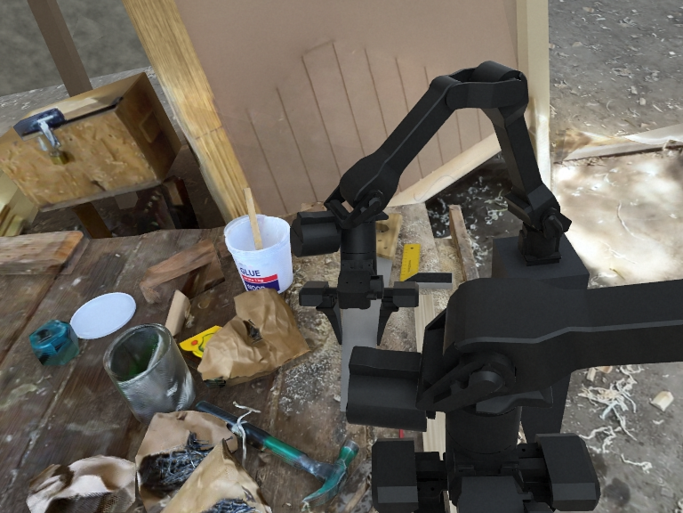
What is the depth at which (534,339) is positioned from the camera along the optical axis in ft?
1.056

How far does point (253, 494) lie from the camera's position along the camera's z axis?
0.686 metres

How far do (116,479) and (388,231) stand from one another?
0.668 m

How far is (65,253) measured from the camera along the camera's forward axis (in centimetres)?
118.6

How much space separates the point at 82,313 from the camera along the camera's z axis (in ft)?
3.497

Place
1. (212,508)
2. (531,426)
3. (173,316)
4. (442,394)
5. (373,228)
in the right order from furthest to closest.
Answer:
(531,426)
(173,316)
(373,228)
(212,508)
(442,394)

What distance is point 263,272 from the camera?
992 millimetres

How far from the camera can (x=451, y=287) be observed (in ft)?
3.217

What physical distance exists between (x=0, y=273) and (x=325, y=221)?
0.871 metres

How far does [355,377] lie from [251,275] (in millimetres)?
623

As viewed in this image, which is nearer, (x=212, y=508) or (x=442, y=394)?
(x=442, y=394)

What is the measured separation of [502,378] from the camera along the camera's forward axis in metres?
0.333

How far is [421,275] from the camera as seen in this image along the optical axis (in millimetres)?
1004

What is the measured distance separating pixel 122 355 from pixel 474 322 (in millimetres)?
660

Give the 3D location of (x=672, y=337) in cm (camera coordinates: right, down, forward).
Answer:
(19.3, 4.7, 31.1)

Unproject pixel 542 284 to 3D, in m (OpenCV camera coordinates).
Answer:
(0.135, 0.019, 0.359)

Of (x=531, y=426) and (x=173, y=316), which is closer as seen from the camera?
(x=173, y=316)

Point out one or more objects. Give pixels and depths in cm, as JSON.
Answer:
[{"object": "metal can", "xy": [170, 386], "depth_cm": 79.5}, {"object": "crumpled brown paper", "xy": [105, 482], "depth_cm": 70.4}, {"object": "brown paper bag", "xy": [279, 341], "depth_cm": 89.5}, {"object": "brown wooden block", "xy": [185, 267], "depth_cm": 104.9}, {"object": "white plastic lid", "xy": [95, 317], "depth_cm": 104.9}, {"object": "hammer", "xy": [331, 486], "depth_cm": 68.6}]
